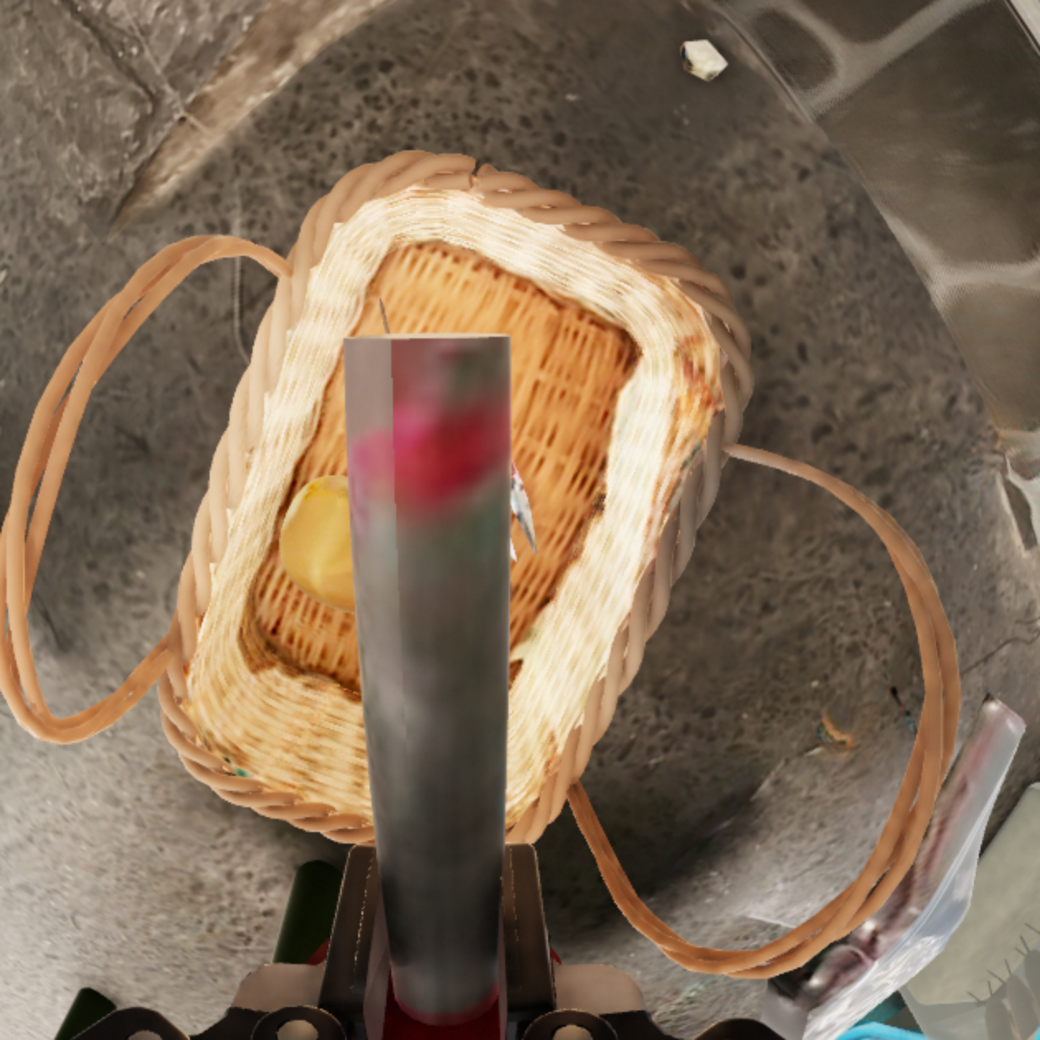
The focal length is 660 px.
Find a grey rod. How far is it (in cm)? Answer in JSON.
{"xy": [454, 664], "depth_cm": 7.6}
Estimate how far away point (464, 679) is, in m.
0.077
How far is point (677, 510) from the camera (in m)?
0.203
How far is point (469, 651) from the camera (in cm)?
7.6
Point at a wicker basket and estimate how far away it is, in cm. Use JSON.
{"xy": [656, 347], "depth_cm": 26.3}
